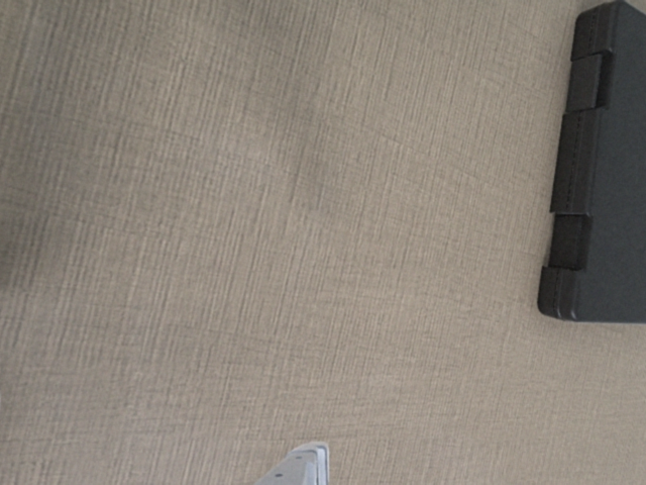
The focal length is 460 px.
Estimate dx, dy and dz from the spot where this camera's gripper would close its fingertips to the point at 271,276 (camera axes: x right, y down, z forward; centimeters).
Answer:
(-3.3, -4.6, 3.4)

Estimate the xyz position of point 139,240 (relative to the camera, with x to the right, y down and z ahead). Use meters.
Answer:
(-0.055, 0.000, 0.140)

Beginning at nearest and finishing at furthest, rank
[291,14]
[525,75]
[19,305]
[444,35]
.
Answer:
[19,305], [291,14], [444,35], [525,75]

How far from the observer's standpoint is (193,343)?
0.149m

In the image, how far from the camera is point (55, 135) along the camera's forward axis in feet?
0.421

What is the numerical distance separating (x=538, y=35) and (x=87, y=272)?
21.0 centimetres

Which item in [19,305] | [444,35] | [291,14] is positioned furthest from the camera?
[444,35]

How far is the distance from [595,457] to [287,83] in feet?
0.862

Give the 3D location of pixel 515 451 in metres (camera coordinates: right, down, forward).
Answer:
(0.096, 0.104, 0.223)

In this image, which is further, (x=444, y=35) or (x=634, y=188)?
(x=634, y=188)

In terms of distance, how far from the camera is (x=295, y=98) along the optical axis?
0.158 m

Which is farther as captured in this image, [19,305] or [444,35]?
[444,35]

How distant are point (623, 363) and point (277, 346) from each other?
0.218 meters

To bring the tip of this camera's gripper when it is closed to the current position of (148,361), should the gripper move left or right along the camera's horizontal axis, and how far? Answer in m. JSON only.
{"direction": "left", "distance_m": 0.068}

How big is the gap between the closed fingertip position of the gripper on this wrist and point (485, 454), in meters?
0.116

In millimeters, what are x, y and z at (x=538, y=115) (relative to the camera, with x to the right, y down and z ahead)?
(102, -60, 212)

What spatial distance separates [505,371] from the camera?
215 millimetres

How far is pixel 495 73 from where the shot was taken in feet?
0.647

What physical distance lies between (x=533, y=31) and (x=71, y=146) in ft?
0.642

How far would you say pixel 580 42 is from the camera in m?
0.213

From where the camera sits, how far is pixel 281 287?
16.1 cm

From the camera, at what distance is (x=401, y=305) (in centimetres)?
18.5

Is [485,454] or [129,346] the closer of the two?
[129,346]

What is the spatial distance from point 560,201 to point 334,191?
0.391 ft

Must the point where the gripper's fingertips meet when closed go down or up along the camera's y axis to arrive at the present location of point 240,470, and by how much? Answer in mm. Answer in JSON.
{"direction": "down", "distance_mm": 21}

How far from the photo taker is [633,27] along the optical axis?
20.6 cm
